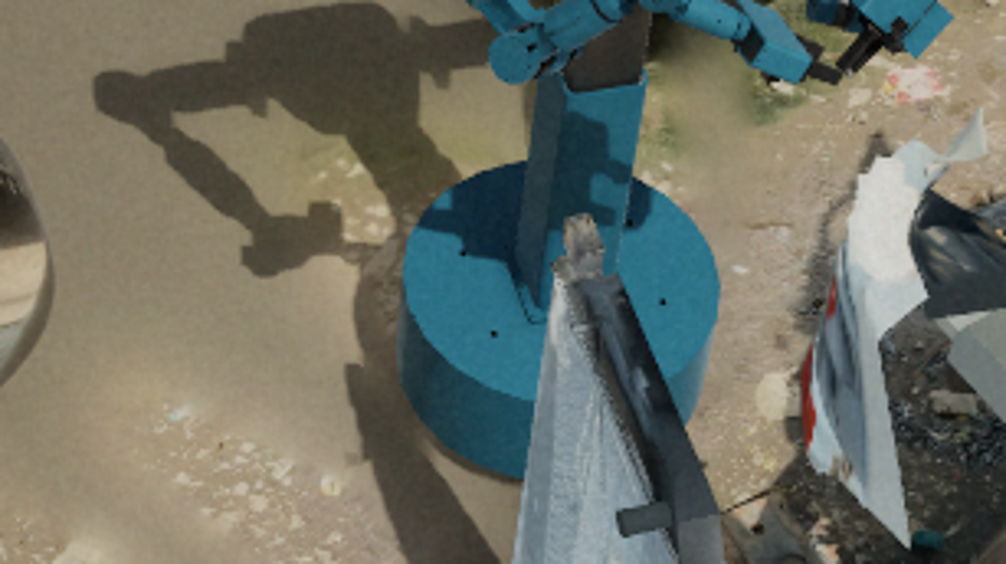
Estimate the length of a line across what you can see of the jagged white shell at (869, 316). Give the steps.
Actual span ≈ 49.0 cm
Opposite edges: (852, 491), (886, 157)
Span in the image = √((886 - 852)² + (491 - 157)²) = 336 px
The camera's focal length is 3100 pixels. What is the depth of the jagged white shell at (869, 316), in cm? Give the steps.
Depth = focal length · actual span / span in the image = 3100 · 49.0 / 336 = 452.1 cm
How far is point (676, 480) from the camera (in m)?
4.265
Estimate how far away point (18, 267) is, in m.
4.939
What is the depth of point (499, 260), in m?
5.448
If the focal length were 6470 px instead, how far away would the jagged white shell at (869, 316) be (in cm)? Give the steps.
Depth = focal length · actual span / span in the image = 6470 · 49.0 / 336 = 943.5 cm
